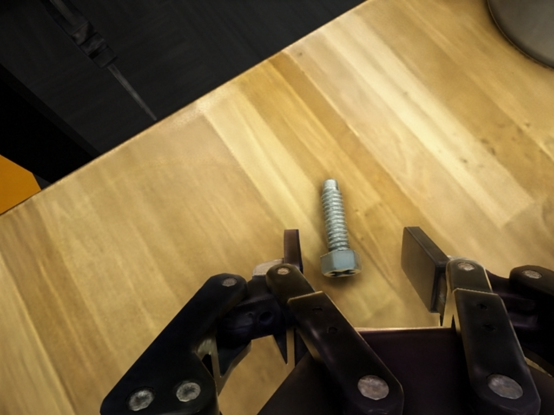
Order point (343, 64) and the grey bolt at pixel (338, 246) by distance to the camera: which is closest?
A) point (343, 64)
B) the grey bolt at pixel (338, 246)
B) the grey bolt at pixel (338, 246)
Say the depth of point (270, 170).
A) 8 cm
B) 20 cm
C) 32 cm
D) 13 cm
B) 20 cm
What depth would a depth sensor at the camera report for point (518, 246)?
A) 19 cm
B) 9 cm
A) 19 cm
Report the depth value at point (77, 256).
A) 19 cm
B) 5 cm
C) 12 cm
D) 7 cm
A) 19 cm
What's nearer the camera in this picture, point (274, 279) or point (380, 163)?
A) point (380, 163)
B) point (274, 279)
B) point (274, 279)
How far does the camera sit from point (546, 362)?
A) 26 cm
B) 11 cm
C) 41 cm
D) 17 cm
B) 11 cm
